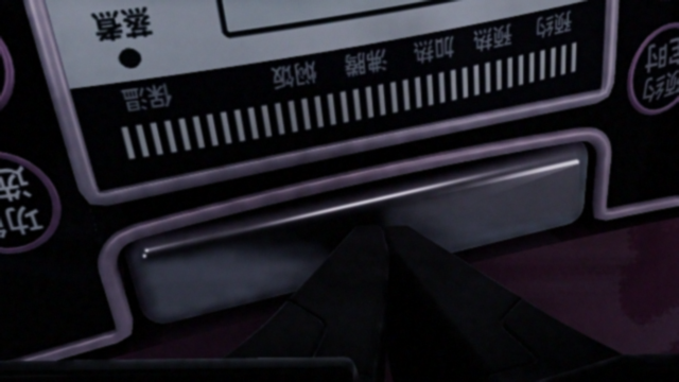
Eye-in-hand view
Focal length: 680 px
**whether pixel (x=397, y=201) is farther from the viewer than pixel (x=581, y=316)
Answer yes or no.**
no

**whether pixel (x=456, y=195) is farther from the viewer than pixel (x=14, y=1)
Answer yes or no.**
yes

**How far away does pixel (x=321, y=192) sit from the point where this was shot? (Unit: centimetres) Reply in plain English.**
Pixel (x=321, y=192) sits about 11.1 cm away.

**Say the depth of pixel (x=90, y=141). (Unit: centimetres) Reply in plain English.**
9.6 cm.

**Please report the distance between the lens and pixel (x=350, y=74). (Unit: centimetres) Reply in plain English.**
Roughly 10.1 cm.

